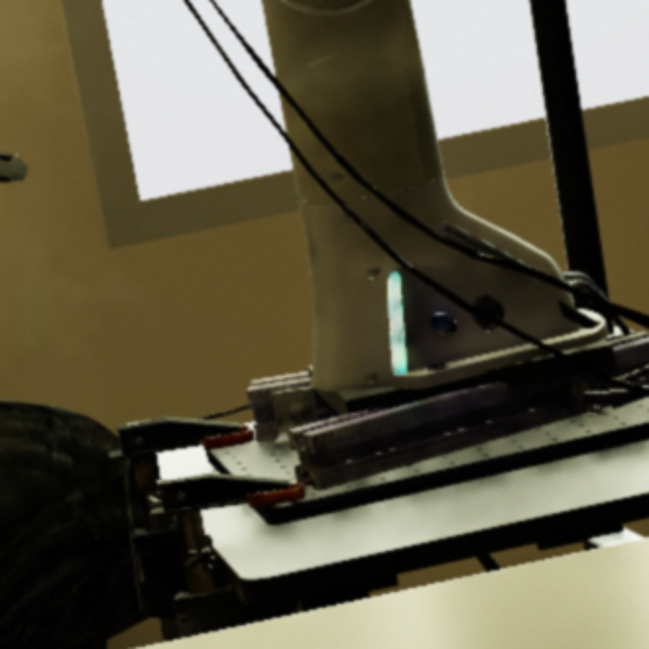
Which is the far one, the spot at pixel [374, 376] or the spot at pixel [103, 351]?
the spot at pixel [103, 351]
Please determine how far apart the spot at pixel [374, 376] and the spot at pixel [73, 571] are.
0.47 m
Which would the camera see as farther away: the spot at pixel [351, 630] or the spot at pixel [394, 148]?
the spot at pixel [394, 148]
Less than 2 m between the lens and the spot at pixel [73, 571]? Yes or no?
no
Say the depth of the spot at pixel [589, 335].
3.72 m
Based on this photo, what's the distance between the spot at pixel [105, 522] and the spot at pixel [589, 335]?
0.52 m
How far would I have to move to get from the spot at pixel [394, 148] to the spot at pixel [351, 630] in a straight line?
1.51 m
